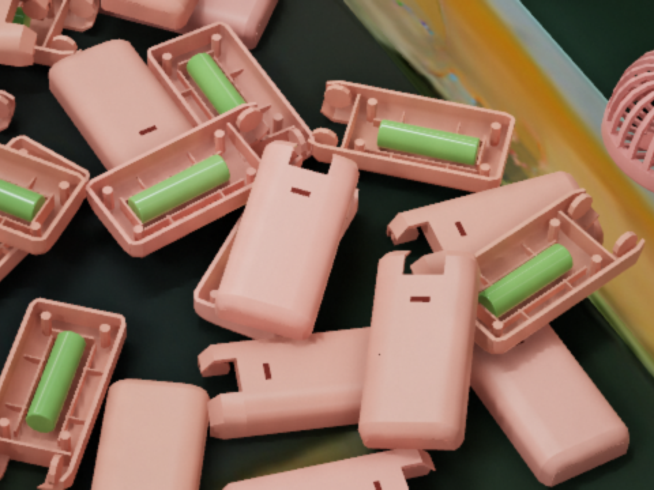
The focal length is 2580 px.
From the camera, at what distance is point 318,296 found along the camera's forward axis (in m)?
1.17

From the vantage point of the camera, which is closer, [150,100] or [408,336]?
[408,336]

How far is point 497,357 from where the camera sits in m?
1.17

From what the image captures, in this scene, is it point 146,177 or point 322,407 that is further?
point 146,177

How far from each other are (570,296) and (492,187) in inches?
3.61

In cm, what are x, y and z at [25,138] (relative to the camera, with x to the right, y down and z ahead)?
(-14.6, -5.2, 124.6)

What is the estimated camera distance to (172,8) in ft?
4.22

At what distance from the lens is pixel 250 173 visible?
1.22m

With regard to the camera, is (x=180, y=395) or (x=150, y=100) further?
(x=150, y=100)

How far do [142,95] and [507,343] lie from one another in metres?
0.23

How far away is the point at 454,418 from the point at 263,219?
0.14m

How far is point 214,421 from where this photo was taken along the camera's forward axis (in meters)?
1.15

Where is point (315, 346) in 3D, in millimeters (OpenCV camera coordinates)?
(-5, 46, 1169)

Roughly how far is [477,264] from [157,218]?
158 millimetres

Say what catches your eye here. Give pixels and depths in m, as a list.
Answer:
- pink handle (82, 342): 1.171 m

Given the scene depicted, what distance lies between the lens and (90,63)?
4.194 ft

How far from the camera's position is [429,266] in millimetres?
1203

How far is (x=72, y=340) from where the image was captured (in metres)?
1.17
